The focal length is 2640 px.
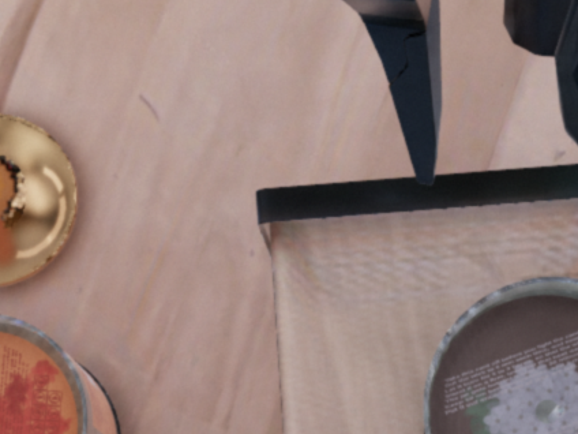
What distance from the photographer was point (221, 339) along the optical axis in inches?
39.56

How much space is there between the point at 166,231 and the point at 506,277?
20.0 cm

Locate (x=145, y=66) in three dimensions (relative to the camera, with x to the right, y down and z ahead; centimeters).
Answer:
(-5.6, -5.9, 102.7)

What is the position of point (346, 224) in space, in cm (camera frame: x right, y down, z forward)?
(1.9, 0.2, 85.9)

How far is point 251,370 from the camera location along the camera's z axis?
3.287 ft

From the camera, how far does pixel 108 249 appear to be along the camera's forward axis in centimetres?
101.4

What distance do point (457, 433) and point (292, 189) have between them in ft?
0.34

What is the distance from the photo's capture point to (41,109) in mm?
1026

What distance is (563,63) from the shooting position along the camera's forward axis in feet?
1.58

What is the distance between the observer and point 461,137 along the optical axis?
3.326 feet

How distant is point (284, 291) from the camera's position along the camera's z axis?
0.86 m

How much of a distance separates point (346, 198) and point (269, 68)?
20.6 centimetres

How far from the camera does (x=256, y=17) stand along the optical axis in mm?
1028

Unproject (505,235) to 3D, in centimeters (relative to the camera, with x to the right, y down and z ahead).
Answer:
(7.0, 0.6, 85.5)

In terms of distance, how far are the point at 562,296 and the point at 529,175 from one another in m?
0.06

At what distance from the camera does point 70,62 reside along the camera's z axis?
1.03 metres
